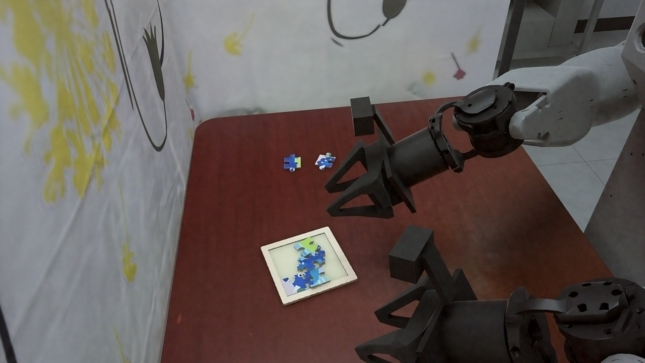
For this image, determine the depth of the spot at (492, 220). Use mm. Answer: about 749 mm
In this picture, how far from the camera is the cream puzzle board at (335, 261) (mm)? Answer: about 691 mm
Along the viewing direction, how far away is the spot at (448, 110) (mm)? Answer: about 989 mm
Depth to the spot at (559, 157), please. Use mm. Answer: about 2044 mm
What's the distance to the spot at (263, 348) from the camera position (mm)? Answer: about 595 mm
